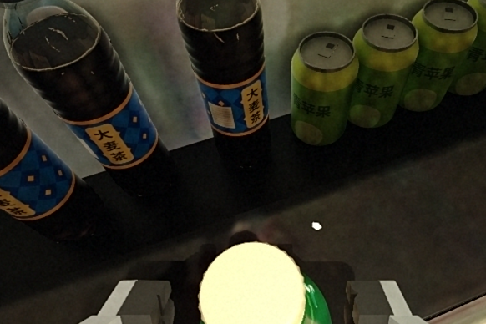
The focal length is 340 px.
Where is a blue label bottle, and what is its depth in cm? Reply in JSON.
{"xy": [97, 77], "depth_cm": 23.6}
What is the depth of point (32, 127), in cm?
31.9
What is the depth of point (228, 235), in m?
0.36
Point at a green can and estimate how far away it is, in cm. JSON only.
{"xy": [323, 75], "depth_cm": 31.3}
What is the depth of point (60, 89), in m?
0.23
